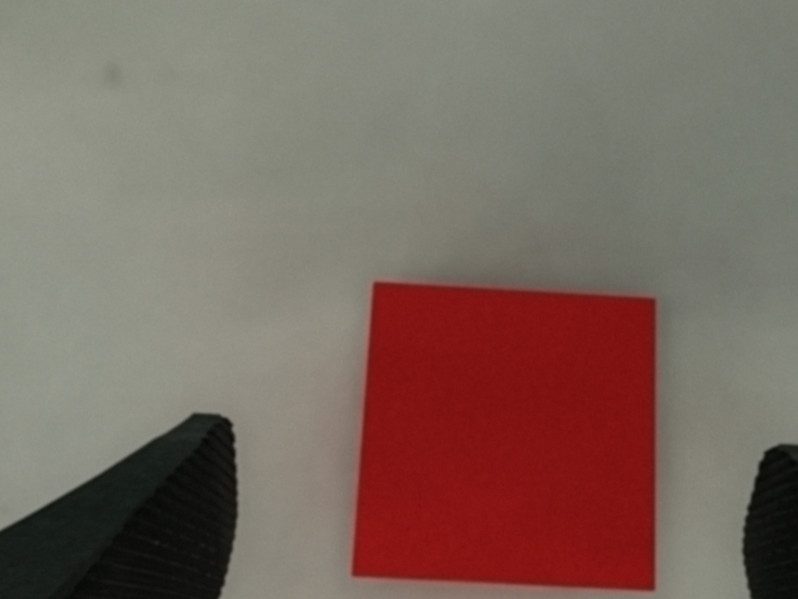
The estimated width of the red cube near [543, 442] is 2 inches.
